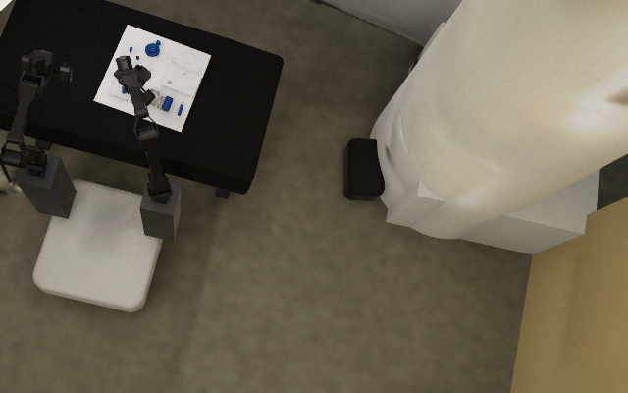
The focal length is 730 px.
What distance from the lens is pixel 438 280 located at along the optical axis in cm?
392.1

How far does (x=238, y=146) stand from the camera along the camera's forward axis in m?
3.13

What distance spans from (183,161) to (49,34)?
0.80 m

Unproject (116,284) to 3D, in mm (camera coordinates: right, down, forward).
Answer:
(-921, 409, 3392)

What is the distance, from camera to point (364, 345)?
3756mm

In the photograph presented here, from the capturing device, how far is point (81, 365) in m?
3.48

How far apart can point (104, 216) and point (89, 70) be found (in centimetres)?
73.1

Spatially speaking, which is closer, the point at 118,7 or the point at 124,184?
the point at 118,7

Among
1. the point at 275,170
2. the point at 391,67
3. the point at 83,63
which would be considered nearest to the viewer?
the point at 83,63

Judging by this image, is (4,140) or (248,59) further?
(4,140)

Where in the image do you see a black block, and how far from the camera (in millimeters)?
[358, 189], 3773 millimeters

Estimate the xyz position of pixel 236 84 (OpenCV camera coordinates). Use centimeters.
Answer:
(-33.9, -49.5, 320.5)

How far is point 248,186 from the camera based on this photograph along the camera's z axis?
312.8 cm

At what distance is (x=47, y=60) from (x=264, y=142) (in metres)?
1.48

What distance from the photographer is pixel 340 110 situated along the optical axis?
160.68 inches

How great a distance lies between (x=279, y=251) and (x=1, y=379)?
57.35 inches

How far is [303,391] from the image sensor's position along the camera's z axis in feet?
11.94

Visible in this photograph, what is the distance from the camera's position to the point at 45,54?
265.9 cm
